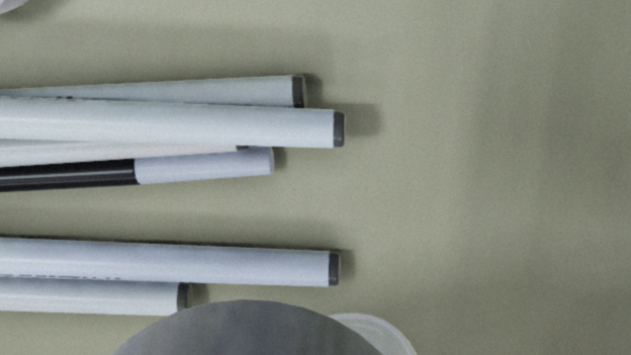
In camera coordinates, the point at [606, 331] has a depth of 304 mm.
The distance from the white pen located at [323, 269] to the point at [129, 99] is 75 mm.
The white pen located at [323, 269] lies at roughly 297 mm from the camera.
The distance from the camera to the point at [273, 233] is 307 mm.
